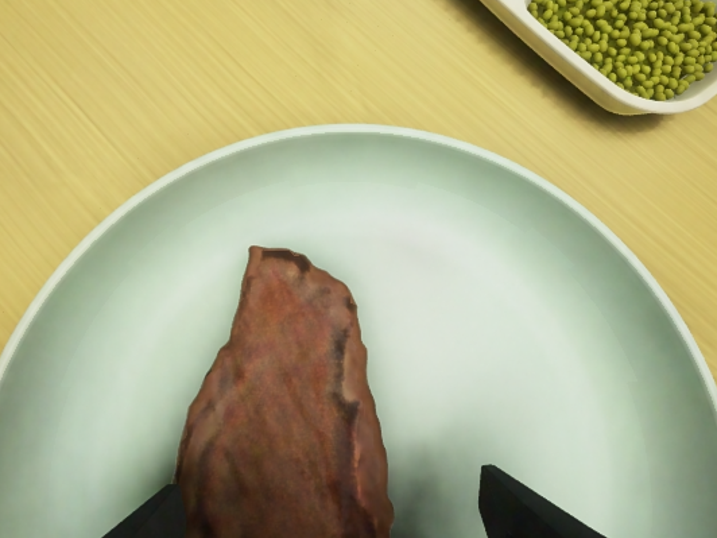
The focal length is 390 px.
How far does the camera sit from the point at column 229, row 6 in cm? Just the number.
17.3
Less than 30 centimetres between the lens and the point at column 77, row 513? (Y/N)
Y
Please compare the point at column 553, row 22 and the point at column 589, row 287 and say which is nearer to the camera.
point at column 589, row 287
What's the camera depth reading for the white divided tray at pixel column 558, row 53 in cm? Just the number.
16.2
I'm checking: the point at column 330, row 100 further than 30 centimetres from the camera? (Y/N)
N
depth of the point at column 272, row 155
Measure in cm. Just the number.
12.7
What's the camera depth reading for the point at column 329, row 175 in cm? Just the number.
14.0
